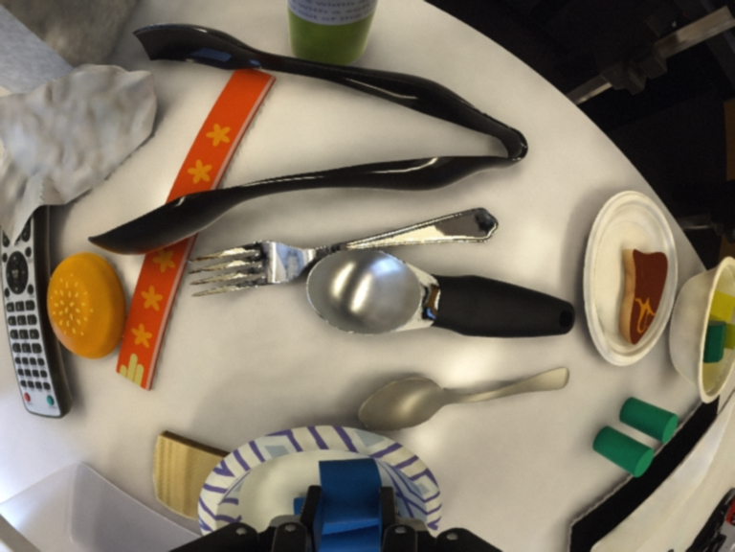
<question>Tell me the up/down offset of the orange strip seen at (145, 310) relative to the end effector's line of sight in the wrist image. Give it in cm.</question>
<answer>9.5 up</answer>
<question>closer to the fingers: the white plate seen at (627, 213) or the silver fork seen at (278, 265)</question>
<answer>silver fork</answer>
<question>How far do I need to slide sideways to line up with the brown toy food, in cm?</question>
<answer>23.0 to the right</answer>
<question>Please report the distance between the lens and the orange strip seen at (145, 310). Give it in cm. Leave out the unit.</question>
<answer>16.9</answer>
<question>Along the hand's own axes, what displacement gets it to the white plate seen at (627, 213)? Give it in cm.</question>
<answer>22.8 to the right, 17.4 up, 5.4 forward</answer>
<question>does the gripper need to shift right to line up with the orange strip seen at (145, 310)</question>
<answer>No.</answer>
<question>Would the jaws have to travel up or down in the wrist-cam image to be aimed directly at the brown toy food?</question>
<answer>up</answer>
